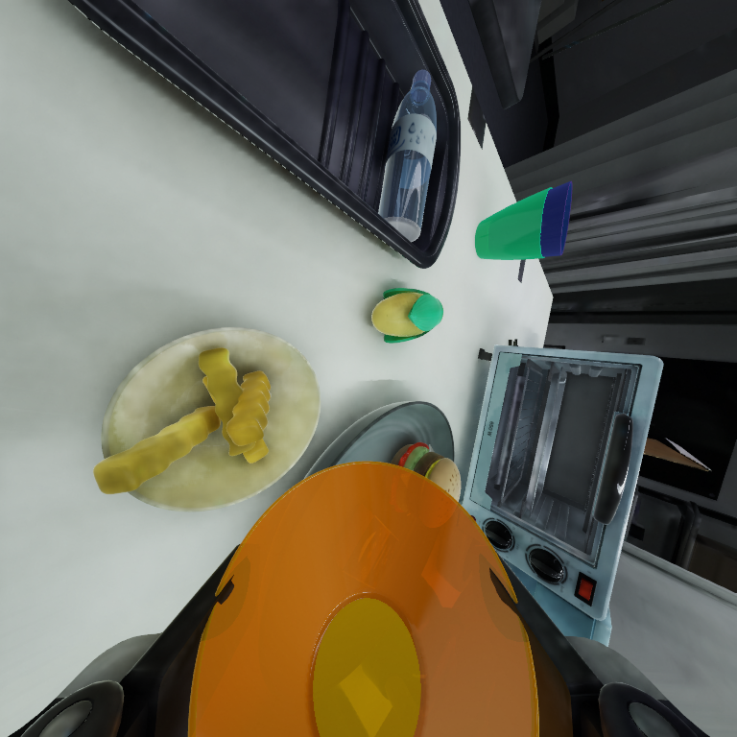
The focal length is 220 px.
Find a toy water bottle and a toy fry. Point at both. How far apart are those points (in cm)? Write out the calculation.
Toy water bottle: pixel (406, 215), depth: about 16.0 cm
Toy fry: pixel (177, 435), depth: about 8.7 cm
Offset across the image: about 17.2 cm
Depth offset = 16.0 - 8.7 = 7.3 cm
Total distance = sqrt(offset across the image^2 + depth offset^2) = sqrt(17.2^2 + 7.3^2) = 18.7 cm
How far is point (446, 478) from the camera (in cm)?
20.8
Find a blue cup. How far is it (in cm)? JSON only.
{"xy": [552, 209], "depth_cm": 24.6}
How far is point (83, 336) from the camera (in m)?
0.089
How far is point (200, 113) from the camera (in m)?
0.103
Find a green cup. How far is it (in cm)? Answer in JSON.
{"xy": [507, 224], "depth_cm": 28.0}
